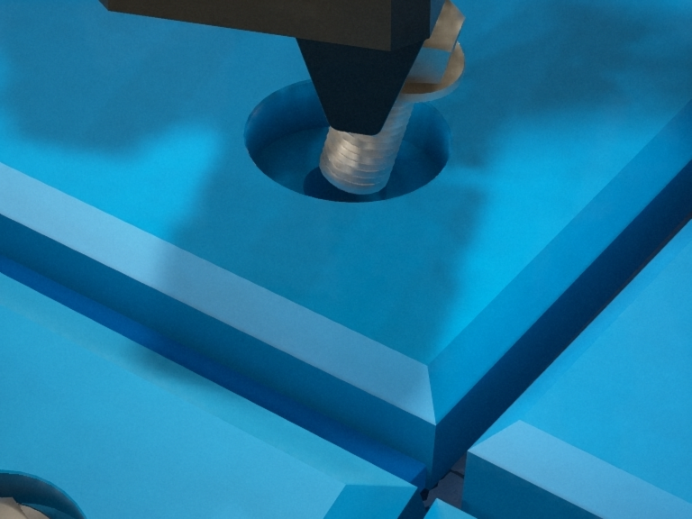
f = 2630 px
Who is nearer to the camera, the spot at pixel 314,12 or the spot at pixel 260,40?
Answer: the spot at pixel 314,12
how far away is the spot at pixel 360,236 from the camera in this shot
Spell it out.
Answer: five hundred fifty-three millimetres
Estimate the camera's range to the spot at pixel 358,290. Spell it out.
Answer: five hundred thirty-nine millimetres
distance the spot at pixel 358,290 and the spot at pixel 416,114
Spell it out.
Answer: seventy millimetres
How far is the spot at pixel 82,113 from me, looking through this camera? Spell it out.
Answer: five hundred eighty-one millimetres
